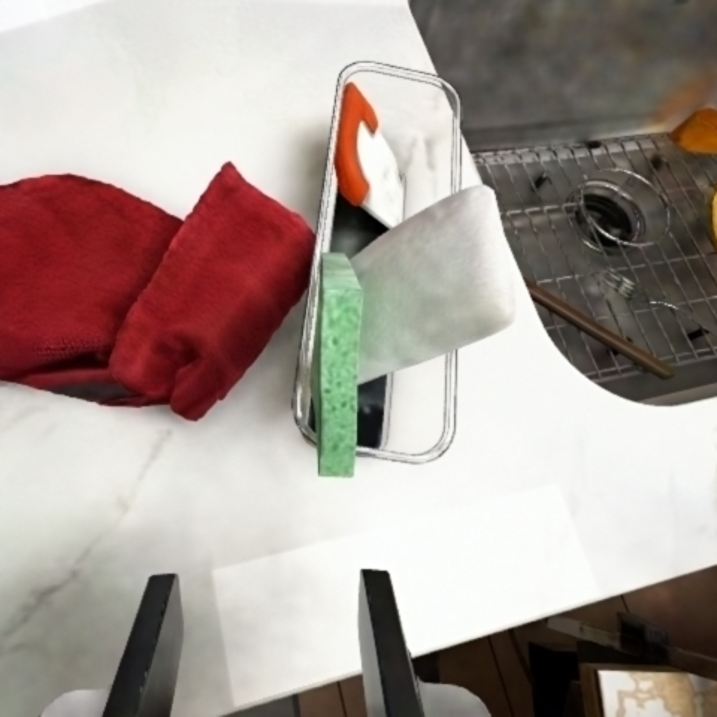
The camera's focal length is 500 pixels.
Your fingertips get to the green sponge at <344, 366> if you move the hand 2 centimetres right, 4 centimetres up and 6 centimetres forward.
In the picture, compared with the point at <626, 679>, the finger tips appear higher.
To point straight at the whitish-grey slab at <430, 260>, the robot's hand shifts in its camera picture up.
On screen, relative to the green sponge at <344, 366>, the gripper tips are lower.
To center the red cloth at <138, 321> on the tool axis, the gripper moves 7 centimetres left and 3 centimetres up.
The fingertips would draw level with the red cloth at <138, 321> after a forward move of 12 centimetres.
